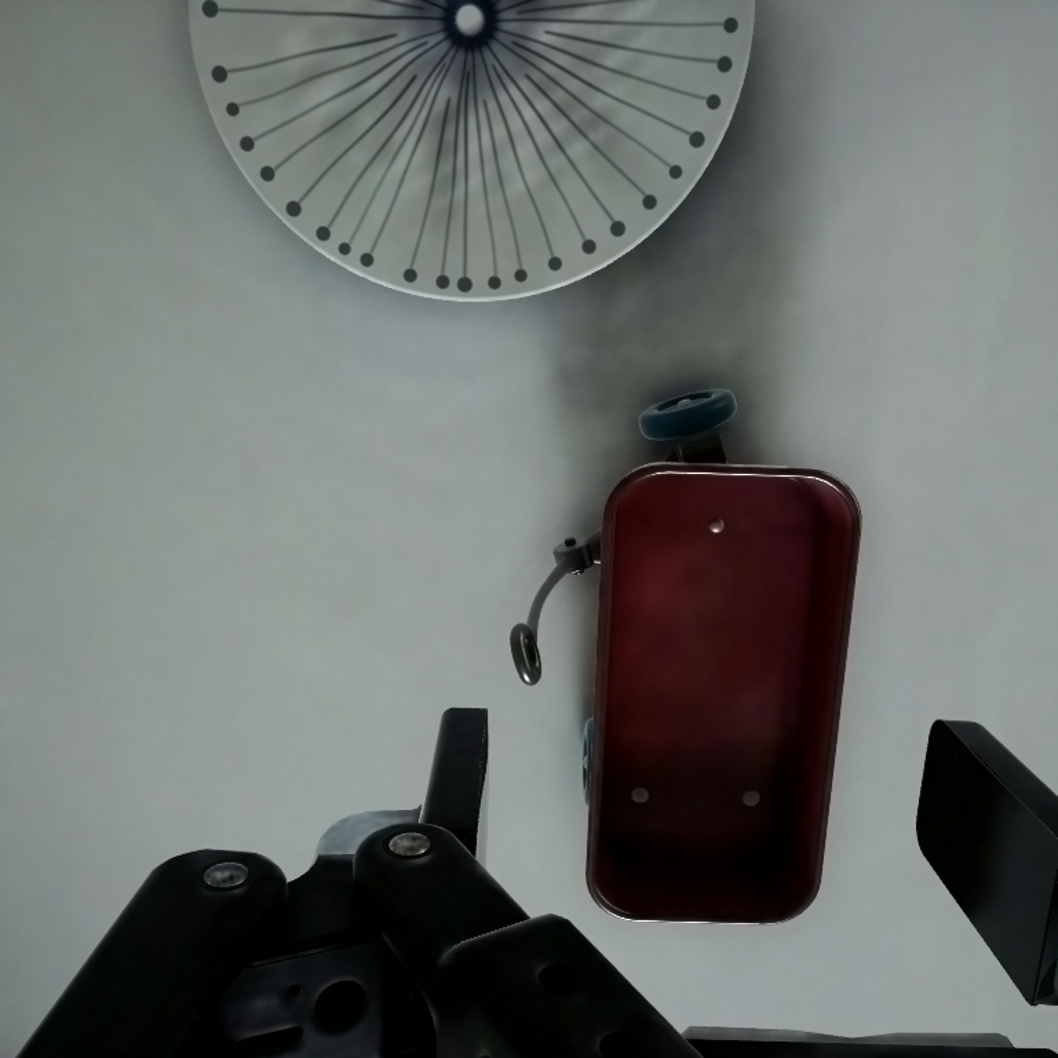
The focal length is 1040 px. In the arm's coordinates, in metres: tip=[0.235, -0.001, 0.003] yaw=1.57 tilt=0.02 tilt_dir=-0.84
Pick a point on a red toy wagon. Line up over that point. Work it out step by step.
Red toy wagon: at (719, 711)
Where the gripper would land: (656, 620)
Error right in the image ≈ 0.015 m
Error up in the image ≈ -0.020 m
Image right, in the arm's axes = (cos(yaw), sin(yaw)) = (cos(1.57), sin(1.57)) = (0.001, 1.000)
Image up, in the arm's axes = (-sin(yaw), cos(yaw)) = (-1.000, 0.001)
Move = error right * image right + error up * image up = 0.015 * (0.001, 1.000) + (-0.020) * (-1.000, 0.001) = (0.020, 0.015) m
Target = tip + move = (0.235, -0.001) + (0.020, 0.015) = (0.255, 0.014) m
Distance to move = sqrt(0.020^2 + 0.015^2) = 0.025 m
Lined up before the move (within 0.02 m)? 0.025 >= 0.02, so no
